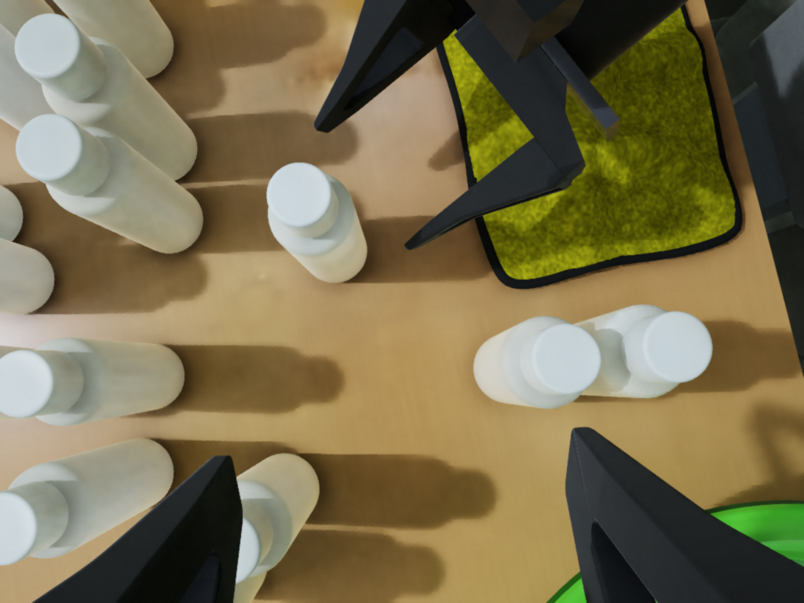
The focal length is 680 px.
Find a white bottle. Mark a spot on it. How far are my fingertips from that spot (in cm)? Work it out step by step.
Where the fingertips would meet: at (402, 469), depth ≈ 11.3 cm
White bottle: at (117, 173), depth ≈ 27.9 cm
Ahead = object depth − fingertip depth = 27.9 − 11.3 = 16.6 cm
Right of the fingertips ≈ -11.7 cm
Down from the fingertips ≈ -8.0 cm
Straight-line distance = √(ahead² + right² + down²) = √(16.6² + (-11.7)² + (-8.0)²) = 21.8 cm
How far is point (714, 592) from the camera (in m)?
0.063
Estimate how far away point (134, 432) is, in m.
0.374
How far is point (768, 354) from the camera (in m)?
0.376
